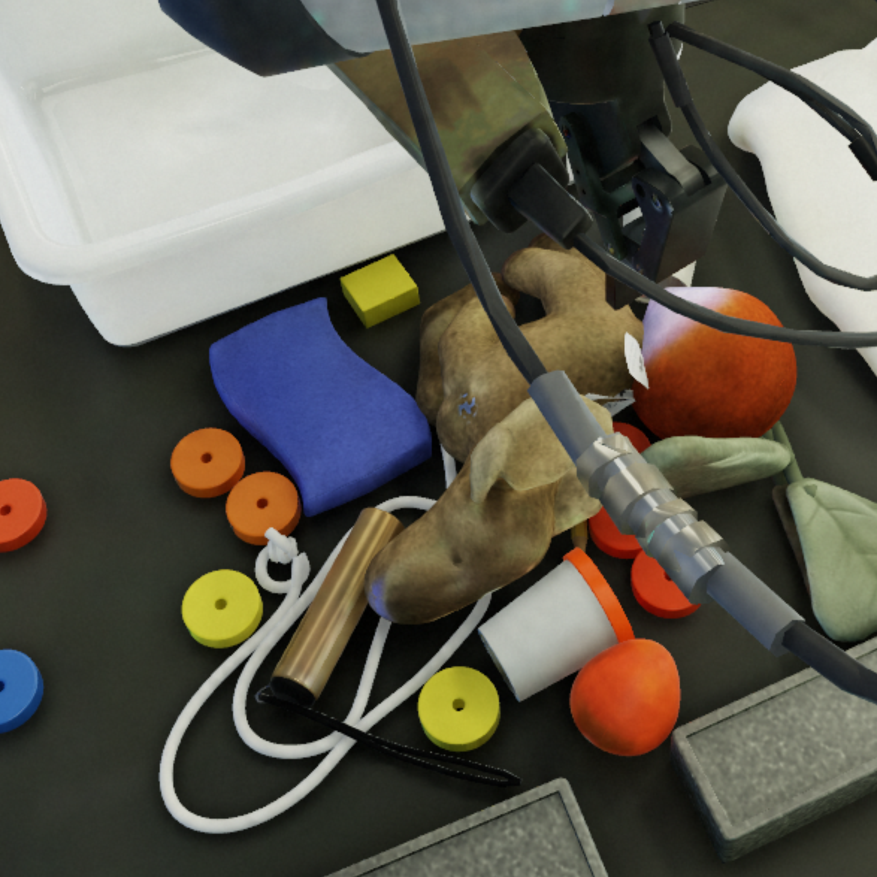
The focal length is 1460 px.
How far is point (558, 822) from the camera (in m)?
0.58
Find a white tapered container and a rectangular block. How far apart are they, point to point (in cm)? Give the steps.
White tapered container: pixel (549, 652), depth ≈ 61.9 cm
Rectangular block: pixel (481, 873), depth ≈ 56.9 cm
Difference across the image ≈ 7.6 cm
Depth difference = 61.9 - 56.9 = 5.0 cm
Distance = sqrt(difference across the image^2 + depth difference^2) = sqrt(7.6^2 + 5.0^2) = 9.1 cm
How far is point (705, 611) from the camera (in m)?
0.67
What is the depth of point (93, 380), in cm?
76.1
